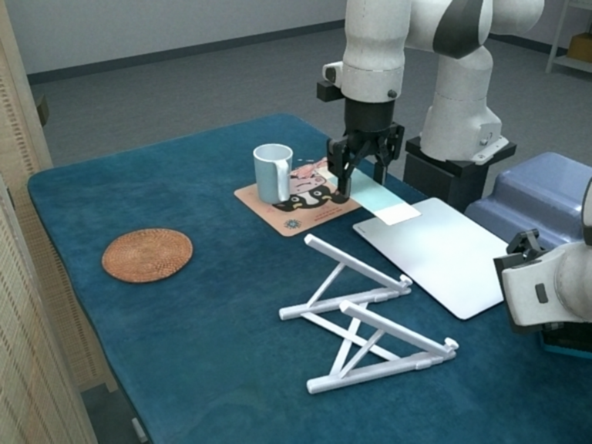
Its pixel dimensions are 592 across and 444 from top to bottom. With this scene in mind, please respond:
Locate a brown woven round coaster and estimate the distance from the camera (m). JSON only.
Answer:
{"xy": [142, 254], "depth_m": 0.924}

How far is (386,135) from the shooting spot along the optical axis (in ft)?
2.743

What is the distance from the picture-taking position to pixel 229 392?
0.691m

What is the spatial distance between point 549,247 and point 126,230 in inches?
32.93

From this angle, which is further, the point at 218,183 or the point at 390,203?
the point at 218,183

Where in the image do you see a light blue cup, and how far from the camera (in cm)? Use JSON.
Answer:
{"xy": [267, 180], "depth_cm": 103.5}

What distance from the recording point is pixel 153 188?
1125 mm

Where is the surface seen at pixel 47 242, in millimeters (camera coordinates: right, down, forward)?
(-604, 50, 1283)

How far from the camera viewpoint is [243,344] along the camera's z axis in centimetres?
76.2

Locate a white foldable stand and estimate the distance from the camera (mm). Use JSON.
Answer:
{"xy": [337, 379], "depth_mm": 693}

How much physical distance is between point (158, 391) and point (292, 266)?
0.316 metres

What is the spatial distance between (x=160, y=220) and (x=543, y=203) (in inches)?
30.34

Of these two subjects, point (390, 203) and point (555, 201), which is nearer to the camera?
point (390, 203)

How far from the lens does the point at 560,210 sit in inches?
41.57

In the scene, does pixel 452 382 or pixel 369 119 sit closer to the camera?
pixel 452 382

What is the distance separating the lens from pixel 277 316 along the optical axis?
810mm

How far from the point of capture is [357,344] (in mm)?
764

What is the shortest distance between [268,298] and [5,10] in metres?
0.757

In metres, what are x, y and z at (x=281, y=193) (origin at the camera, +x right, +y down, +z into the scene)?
(-0.027, -0.054, 1.006)

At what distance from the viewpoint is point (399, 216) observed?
2.665 ft
